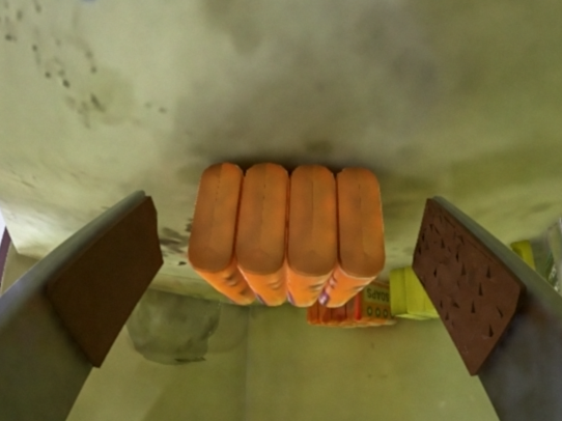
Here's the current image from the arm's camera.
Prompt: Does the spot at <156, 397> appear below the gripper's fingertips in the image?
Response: yes

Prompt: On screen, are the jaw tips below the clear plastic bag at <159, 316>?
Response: no

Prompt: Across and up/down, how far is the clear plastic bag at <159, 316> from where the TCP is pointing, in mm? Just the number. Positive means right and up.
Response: (-164, -184)

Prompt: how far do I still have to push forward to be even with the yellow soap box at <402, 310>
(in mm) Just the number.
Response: 80

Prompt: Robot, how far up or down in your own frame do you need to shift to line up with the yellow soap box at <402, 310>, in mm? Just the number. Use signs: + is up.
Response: -106

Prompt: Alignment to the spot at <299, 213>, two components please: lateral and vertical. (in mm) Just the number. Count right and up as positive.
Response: (4, 3)

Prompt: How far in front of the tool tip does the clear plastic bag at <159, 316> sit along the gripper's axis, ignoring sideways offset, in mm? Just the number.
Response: 158

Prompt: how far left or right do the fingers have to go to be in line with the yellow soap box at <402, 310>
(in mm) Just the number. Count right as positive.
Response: 83

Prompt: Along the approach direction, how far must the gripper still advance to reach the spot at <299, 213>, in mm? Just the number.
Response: 6

